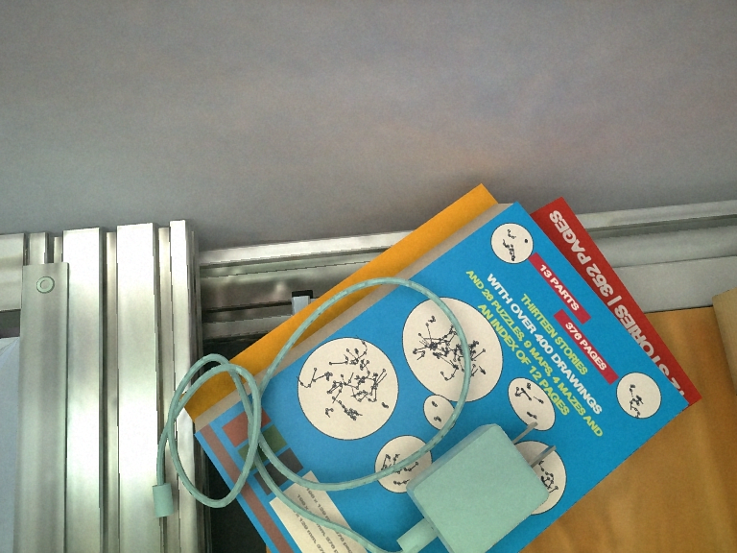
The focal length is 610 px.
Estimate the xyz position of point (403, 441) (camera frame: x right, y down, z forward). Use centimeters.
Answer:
(1.6, 7.6, 28.3)

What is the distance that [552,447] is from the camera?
0.881 feet

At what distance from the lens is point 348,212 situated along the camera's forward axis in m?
0.38

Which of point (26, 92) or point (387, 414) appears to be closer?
point (26, 92)

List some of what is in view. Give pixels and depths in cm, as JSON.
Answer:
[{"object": "mint green charger", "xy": [464, 501], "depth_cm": 25.1}, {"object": "mint green charging cable", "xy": [412, 539], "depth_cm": 25.7}]

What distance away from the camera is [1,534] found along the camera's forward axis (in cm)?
30.4

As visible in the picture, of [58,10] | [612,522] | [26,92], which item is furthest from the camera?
[612,522]

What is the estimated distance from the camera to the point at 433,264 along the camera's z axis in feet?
1.00

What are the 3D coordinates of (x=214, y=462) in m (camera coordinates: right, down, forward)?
(-0.070, 0.084, 0.277)

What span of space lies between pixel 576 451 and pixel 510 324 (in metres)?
0.07

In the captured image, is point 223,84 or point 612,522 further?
point 612,522

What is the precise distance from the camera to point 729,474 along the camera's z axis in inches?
12.99

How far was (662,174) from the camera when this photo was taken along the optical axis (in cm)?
37.5

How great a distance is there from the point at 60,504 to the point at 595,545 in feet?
0.90

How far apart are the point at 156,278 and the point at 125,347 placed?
0.04m

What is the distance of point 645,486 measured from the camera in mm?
327

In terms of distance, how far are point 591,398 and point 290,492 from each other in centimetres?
14.8

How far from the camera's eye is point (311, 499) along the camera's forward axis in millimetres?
275
